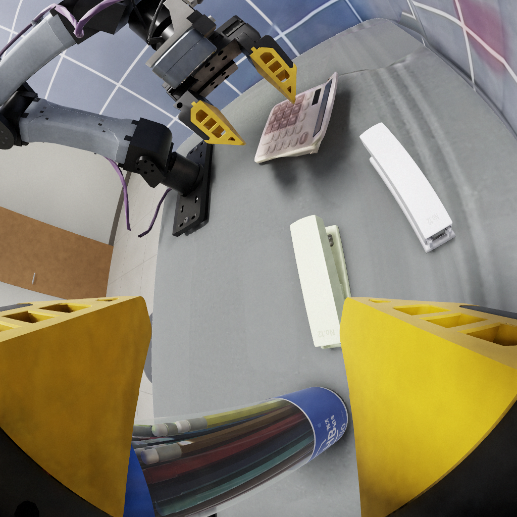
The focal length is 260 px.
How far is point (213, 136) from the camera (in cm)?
21.9
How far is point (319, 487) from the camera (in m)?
0.18
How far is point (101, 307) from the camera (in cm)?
5.0
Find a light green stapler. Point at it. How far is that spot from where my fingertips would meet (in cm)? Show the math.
Where the fingertips would meet: at (243, 312), depth ≈ 7.5 cm
Light green stapler: at (311, 245), depth ≈ 21.4 cm
Forward = object depth − fingertip depth = 21.4 − 7.5 = 13.9 cm
Right of the fingertips ≈ 5.0 cm
Down from the fingertips ≈ -2.7 cm
Total distance = √(forward² + right² + down²) = √(13.9² + 5.0² + (-2.7)²) = 15.0 cm
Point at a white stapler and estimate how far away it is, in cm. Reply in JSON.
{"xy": [405, 170], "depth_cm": 17.6}
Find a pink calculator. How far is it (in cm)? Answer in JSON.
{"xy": [306, 114], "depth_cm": 30.3}
